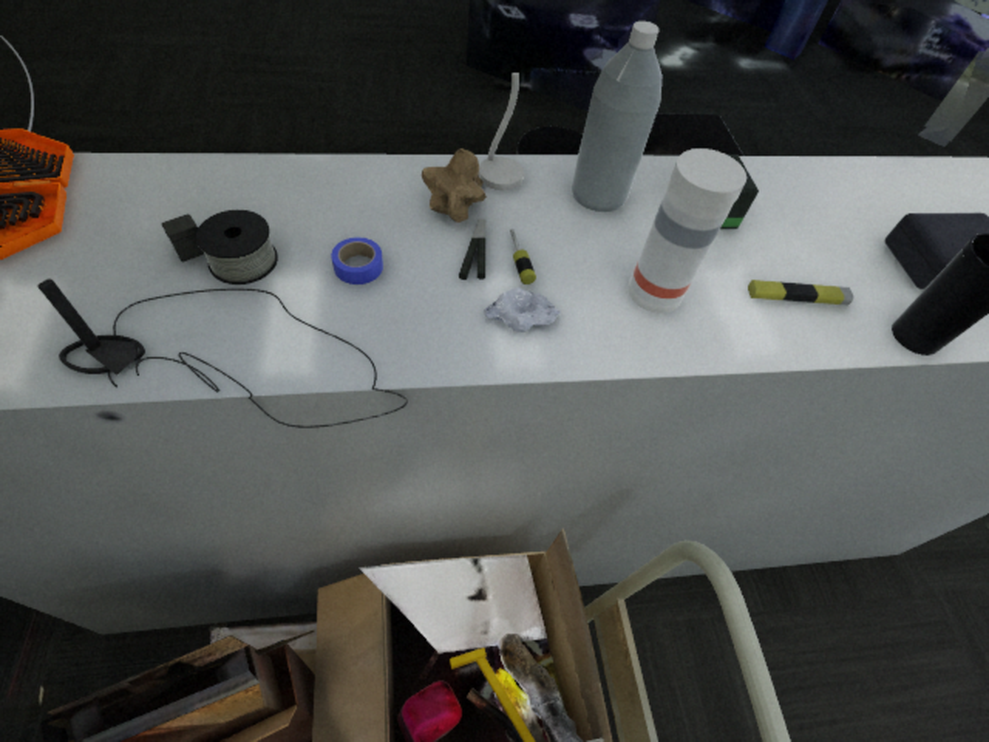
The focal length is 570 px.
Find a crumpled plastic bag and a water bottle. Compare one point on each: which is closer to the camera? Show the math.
Crumpled plastic bag: at (532, 306), depth ≈ 74.1 cm
Water bottle: at (611, 181), depth ≈ 82.9 cm
Depths: 74.1 < 82.9
Closer to the camera: crumpled plastic bag
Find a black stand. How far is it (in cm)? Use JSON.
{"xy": [105, 353], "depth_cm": 63.8}
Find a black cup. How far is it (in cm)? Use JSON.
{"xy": [965, 286], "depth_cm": 67.3}
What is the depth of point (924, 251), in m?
0.82
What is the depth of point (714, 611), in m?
1.59
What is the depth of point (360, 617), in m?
1.05
